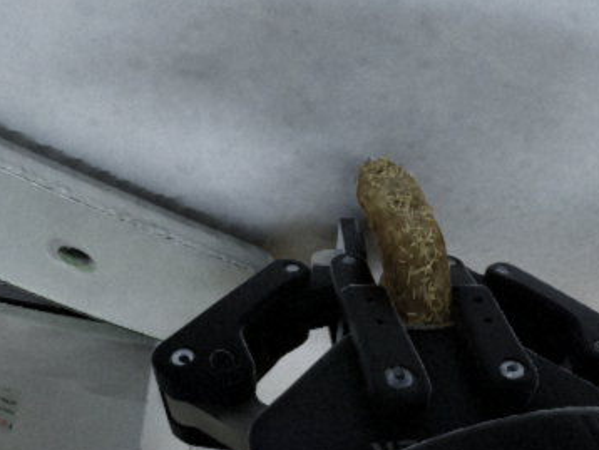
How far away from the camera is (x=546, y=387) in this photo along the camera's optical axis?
0.237ft

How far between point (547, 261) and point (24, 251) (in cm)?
26.5

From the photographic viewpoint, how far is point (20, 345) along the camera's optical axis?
7.68 inches

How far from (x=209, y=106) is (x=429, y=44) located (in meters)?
0.072

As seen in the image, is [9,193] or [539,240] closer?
[9,193]

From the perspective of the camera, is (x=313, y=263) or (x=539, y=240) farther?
(x=539, y=240)

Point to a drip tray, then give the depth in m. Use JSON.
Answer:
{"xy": [24, 196], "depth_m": 0.122}

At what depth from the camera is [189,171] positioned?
147mm

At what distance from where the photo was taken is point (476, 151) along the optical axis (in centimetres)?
13.5

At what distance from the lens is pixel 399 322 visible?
0.285 feet

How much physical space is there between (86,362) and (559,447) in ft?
0.766

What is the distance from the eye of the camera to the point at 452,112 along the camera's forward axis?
0.405 ft

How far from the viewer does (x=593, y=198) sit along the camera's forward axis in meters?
0.148

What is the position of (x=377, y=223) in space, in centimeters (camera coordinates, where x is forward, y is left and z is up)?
(11.7, -2.3, 0.1)

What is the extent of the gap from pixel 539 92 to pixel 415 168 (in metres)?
0.055

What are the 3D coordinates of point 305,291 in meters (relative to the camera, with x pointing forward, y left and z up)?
(0.116, -0.002, -0.020)

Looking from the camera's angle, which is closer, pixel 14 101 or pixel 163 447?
pixel 14 101

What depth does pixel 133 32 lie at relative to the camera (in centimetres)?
10.4
